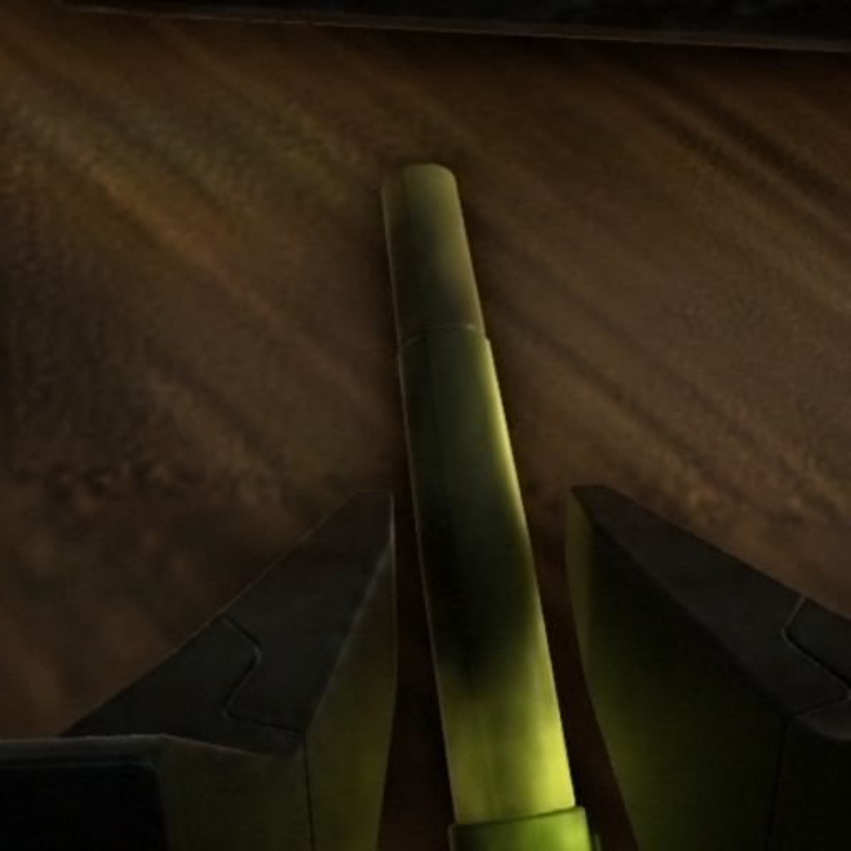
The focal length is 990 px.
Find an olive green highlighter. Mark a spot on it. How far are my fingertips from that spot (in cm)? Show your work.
Where the fingertips would meet: pixel (478, 532), depth ≈ 11.1 cm
Olive green highlighter: pixel (497, 569), depth ≈ 10.8 cm
Forward = object depth - fingertip depth = 10.8 - 11.1 = -0.3 cm
Right of the fingertips ≈ 0.2 cm
Down from the fingertips ≈ 0.4 cm
Straight-line distance = √(forward² + right² + down²) = √((-0.3)² + 0.2² + 0.4²) = 0.5 cm
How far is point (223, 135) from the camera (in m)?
0.142
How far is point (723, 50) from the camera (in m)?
0.146
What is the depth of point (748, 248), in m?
0.136
